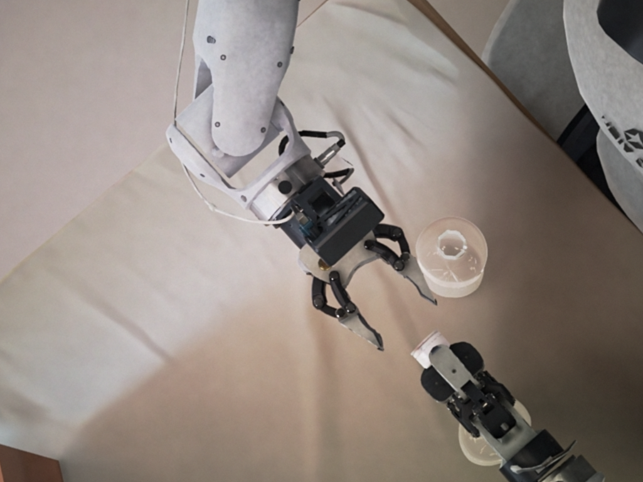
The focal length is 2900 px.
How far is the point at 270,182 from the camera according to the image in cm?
263.0

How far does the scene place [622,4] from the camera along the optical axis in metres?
2.017

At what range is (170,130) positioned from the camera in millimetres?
2657

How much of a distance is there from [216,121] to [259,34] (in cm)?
8.8

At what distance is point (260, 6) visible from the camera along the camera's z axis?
8.532ft

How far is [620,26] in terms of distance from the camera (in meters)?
2.022

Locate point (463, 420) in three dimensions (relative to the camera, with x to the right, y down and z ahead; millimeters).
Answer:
(127, 161, 2605)

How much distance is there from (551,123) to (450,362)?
0.558 metres

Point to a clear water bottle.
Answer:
(460, 271)

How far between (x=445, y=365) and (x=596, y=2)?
0.434 meters

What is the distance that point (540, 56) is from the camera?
310.8 centimetres

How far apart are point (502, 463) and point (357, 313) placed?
189 millimetres

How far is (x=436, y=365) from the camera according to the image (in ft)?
8.586

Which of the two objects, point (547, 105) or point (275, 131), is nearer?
point (275, 131)

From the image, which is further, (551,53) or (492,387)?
(551,53)

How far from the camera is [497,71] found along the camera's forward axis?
10.262 feet

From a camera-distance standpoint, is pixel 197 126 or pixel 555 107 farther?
pixel 555 107

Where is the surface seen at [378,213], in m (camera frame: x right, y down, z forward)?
(0.050, -0.024, 2.549)
